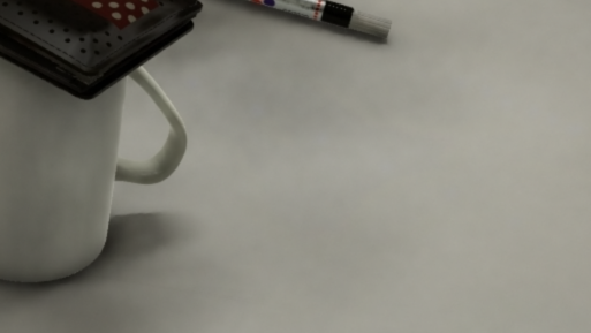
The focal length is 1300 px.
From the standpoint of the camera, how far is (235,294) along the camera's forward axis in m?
0.652

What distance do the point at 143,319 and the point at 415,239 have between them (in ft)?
0.572

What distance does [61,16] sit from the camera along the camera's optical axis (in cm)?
53.4

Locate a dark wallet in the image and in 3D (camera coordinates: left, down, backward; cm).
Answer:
[67, 9], at (9.4, -6.5, -53.9)

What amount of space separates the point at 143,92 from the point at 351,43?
0.172 meters

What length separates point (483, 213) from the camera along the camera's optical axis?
758 mm

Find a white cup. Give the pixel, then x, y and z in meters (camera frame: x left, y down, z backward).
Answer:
[0,211], at (0.135, 0.020, -0.598)

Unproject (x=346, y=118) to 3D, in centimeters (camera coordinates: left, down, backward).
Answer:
(-3.1, -3.0, -80.5)

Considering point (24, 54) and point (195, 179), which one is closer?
point (24, 54)

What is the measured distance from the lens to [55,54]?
521 mm

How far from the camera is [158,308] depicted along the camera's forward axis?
0.631m

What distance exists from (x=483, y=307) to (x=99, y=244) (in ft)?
0.670

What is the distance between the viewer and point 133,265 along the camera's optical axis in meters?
0.651

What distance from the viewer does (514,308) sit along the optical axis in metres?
0.696

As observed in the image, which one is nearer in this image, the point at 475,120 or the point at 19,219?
the point at 19,219

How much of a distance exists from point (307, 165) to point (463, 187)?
9.7 centimetres

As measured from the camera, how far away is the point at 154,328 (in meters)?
0.619

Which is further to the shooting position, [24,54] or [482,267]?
[482,267]

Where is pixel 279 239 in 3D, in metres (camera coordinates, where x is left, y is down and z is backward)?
(0.009, 0.039, -0.695)
